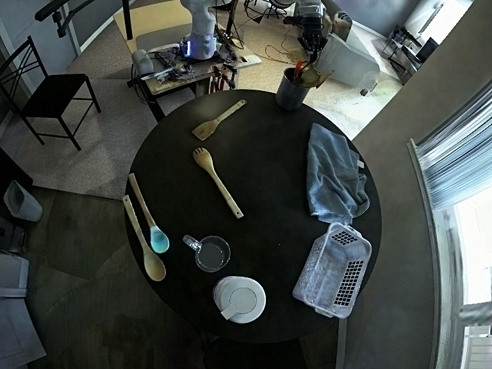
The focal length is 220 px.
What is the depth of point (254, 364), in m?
0.782
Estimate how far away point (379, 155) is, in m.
1.247
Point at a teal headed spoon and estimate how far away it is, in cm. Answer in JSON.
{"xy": [157, 244], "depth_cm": 62.5}
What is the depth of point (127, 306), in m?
1.110
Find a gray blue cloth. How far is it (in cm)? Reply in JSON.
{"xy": [338, 188], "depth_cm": 83.3}
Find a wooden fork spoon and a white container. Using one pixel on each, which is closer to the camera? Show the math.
Wooden fork spoon: at (205, 157), depth ≈ 78.2 cm
White container: at (249, 301), depth ≈ 43.7 cm
Compare the depths: 43.7 < 78.2
Closer to the camera: white container
